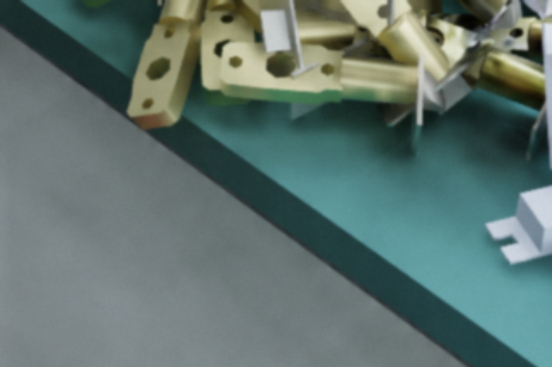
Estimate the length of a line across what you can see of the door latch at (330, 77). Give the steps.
Physical size ~ 9.4 cm
Edge pixels: (228, 43), (433, 111)
Apparent size = sqrt((433 - 228)**2 + (111 - 43)**2) = 216 px
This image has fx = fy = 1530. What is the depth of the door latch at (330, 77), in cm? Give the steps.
Depth = focal length * physical size / apparent size = 1530 * 9.4 / 216 = 66.6 cm
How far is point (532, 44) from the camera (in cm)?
68.4
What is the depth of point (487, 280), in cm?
61.8
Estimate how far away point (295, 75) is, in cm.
65.9
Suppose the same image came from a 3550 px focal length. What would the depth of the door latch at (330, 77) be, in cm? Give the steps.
Depth = focal length * physical size / apparent size = 3550 * 9.4 / 216 = 154.5 cm
